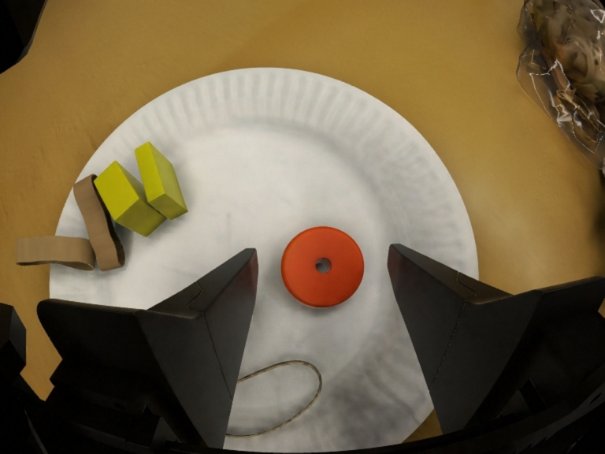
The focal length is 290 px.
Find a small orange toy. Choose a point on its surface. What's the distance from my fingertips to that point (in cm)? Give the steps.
Where the fingertips would meet: at (323, 258), depth ≈ 11.4 cm
Small orange toy: at (311, 247), depth ≈ 12.8 cm
Forward = object depth - fingertip depth = 12.8 - 11.4 = 1.4 cm
Right of the fingertips ≈ -0.4 cm
Down from the fingertips ≈ -0.4 cm
Distance = √(forward² + right² + down²) = √(1.4² + (-0.4)² + (-0.4)²) = 1.5 cm
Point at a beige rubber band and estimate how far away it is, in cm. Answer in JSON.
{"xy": [64, 249], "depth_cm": 11.1}
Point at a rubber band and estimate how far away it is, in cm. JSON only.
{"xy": [288, 421], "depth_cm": 11.3}
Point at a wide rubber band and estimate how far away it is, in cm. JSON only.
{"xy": [97, 234], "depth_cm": 12.2}
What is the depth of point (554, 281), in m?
0.14
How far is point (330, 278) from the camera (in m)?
0.12
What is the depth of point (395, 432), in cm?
10.4
